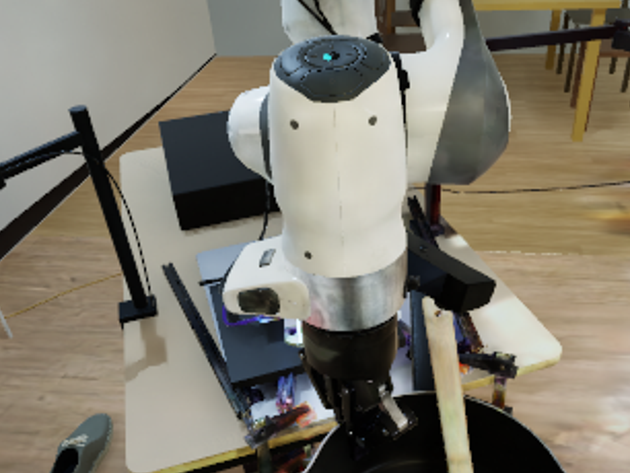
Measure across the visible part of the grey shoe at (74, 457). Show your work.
True span ≈ 12.0 cm
Opposite edges: (57, 448), (96, 470)
Apparent span = √((96 - 57)² + (470 - 448)²) = 45 px
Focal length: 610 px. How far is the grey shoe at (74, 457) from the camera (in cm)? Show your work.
Distance from the camera = focal length · true span / apparent span = 610 · 12.0 / 45 = 162.7 cm
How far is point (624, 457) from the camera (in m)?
1.674
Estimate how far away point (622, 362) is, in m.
1.966
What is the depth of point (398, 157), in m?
0.372
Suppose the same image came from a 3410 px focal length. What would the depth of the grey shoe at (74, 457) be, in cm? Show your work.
Distance from the camera = focal length · true span / apparent span = 3410 · 12.0 / 45 = 909.3 cm
